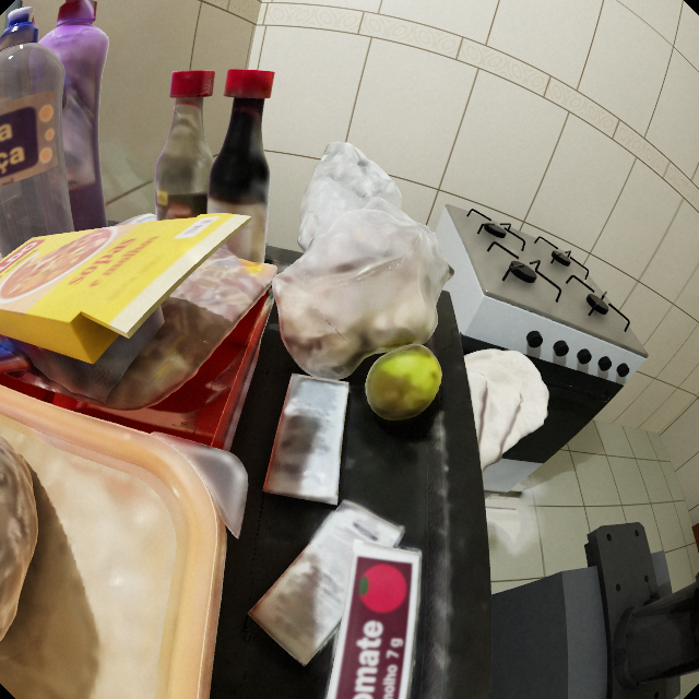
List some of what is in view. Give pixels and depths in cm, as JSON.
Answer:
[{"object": "yellow food box", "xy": [45, 306], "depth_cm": 6.9}, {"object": "green fruit", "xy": [390, 376], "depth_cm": 17.9}, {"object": "silvery-white sachet", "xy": [299, 614], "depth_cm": 11.3}, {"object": "white sachet", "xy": [305, 450], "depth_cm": 16.8}]

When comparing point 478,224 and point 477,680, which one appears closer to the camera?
point 477,680

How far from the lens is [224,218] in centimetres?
10.3

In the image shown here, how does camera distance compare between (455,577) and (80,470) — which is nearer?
(80,470)

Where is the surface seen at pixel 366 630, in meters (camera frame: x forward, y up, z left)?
(0.110, -0.124, -0.007)

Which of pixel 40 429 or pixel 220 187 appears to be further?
pixel 220 187

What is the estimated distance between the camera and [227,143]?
0.529 feet

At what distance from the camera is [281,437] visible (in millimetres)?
173

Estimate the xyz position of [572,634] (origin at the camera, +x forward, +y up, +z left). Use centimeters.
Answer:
(11.4, -17.0, -13.3)

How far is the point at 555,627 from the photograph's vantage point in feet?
0.411

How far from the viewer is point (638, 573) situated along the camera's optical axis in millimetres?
136

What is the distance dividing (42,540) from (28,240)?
17.6 centimetres

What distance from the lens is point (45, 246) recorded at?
113mm

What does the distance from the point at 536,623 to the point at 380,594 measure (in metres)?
0.130

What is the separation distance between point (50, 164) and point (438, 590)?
1.024 ft

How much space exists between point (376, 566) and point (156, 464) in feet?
0.371

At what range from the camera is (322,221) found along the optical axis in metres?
0.218

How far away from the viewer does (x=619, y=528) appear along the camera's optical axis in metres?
0.166
